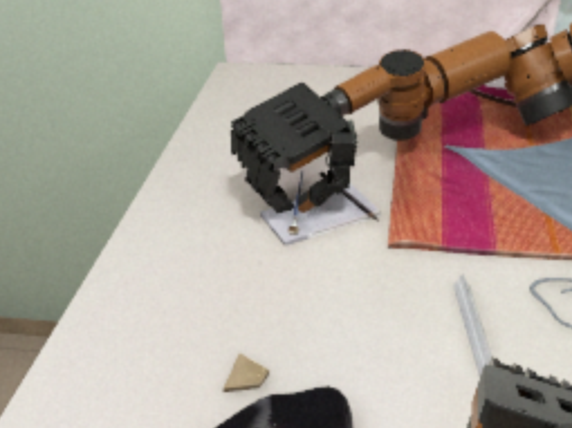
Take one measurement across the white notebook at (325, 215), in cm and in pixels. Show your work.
True size ≈ 15.2 cm
Opposite edges: (271, 229), (358, 207)
Size in pixels = √((358 − 271)² + (229 − 207)²) = 90 px
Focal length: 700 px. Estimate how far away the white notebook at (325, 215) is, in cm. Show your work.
Depth = focal length × true size ÷ size in pixels = 700 × 15.2 ÷ 90 = 118.2 cm
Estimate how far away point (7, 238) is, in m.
2.165
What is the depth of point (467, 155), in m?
1.288
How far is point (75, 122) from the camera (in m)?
1.871
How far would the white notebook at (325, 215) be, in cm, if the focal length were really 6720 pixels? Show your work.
Depth = focal length × true size ÷ size in pixels = 6720 × 15.2 ÷ 90 = 1134.9 cm
